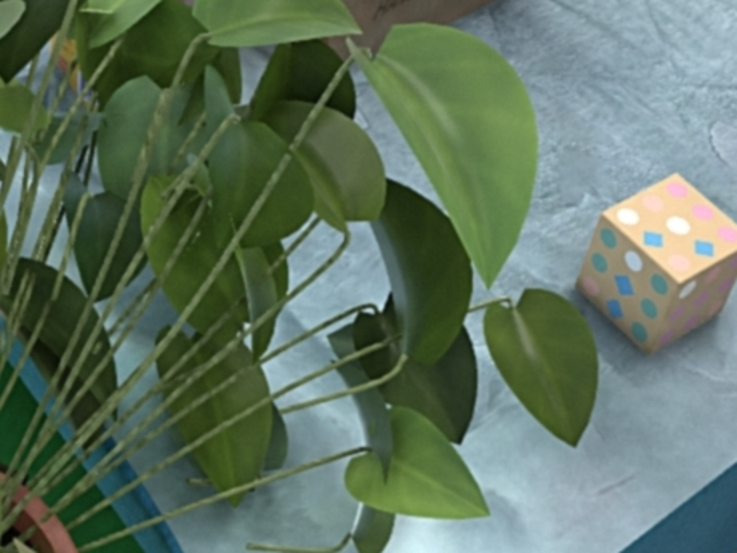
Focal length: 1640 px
camera depth of the spot at pixel (210, 188) = 25.1 inches
camera depth of the dotted cube seen at (652, 234) = 32.2 inches
camera depth of the spot at pixel (306, 10) = 23.7 inches
camera depth of the spot at pixel (505, 181) = 22.1 inches
camera depth of the spot at pixel (407, 337) = 26.8 inches
camera depth of the spot at pixel (297, 116) = 25.3 inches
